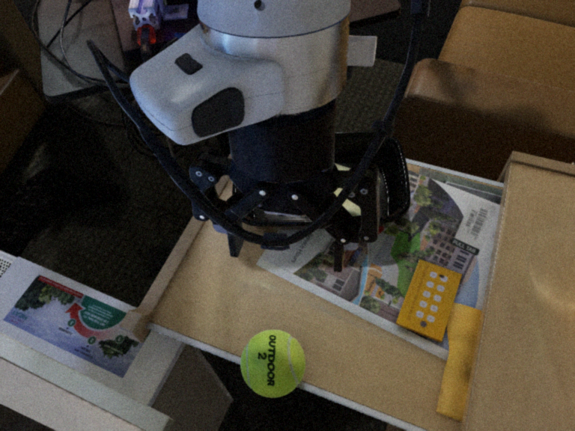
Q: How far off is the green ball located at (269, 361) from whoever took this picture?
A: 44.8 cm
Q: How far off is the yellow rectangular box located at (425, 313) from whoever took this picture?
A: 52.2 cm
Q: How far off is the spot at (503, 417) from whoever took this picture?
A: 43.6 cm
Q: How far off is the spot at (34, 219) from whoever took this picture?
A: 147.3 cm
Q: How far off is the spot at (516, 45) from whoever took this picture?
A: 112.8 cm
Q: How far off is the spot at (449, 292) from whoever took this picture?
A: 53.4 cm
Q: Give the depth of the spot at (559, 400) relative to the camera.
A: 44.1 cm
